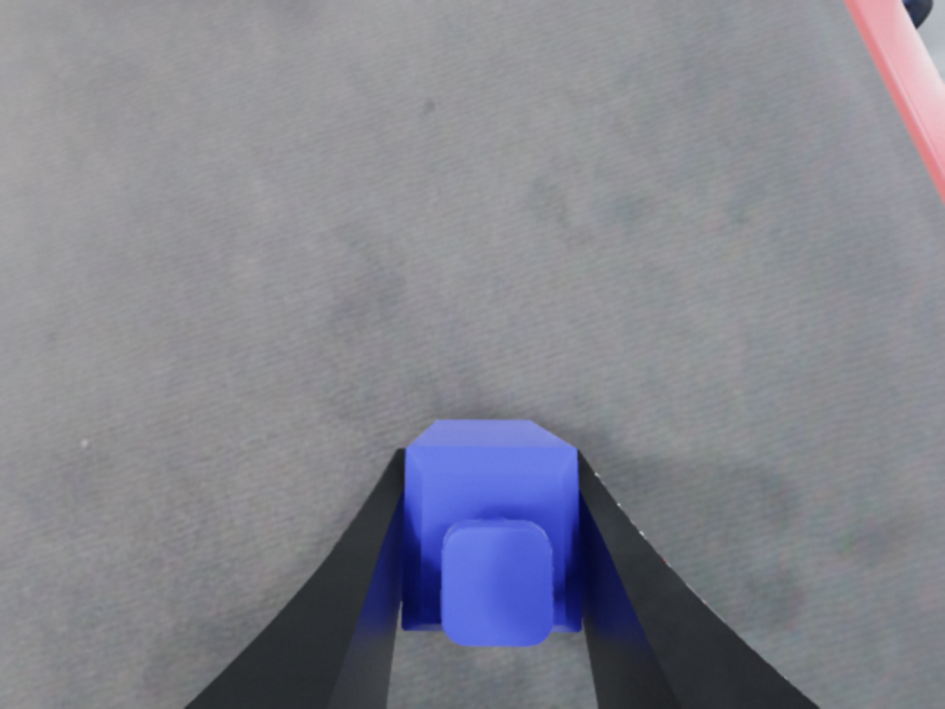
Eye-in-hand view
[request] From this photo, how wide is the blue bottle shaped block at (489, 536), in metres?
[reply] About 0.045 metres across.
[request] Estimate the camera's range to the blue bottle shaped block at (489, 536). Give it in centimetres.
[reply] About 6.3 centimetres.
